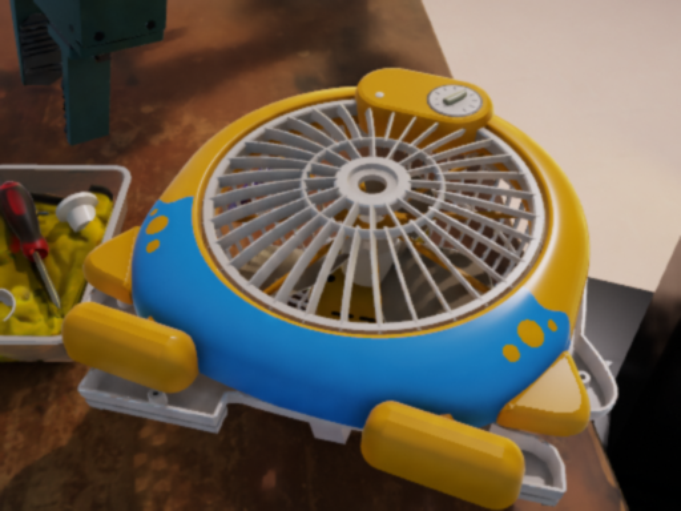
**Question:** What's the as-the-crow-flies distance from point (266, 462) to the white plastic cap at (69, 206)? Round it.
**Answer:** Roughly 9 in

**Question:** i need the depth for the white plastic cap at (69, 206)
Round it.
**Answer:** Roughly 21 in

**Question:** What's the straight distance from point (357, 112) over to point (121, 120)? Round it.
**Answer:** Roughly 11 in

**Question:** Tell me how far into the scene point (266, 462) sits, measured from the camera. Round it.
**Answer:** Roughly 17 in

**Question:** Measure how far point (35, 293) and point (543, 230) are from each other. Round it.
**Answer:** Roughly 13 in

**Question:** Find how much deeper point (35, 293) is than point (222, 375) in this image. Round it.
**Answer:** Roughly 6 in

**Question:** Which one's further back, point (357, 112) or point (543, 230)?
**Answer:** Point (357, 112)

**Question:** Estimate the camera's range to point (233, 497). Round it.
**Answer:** Roughly 16 in

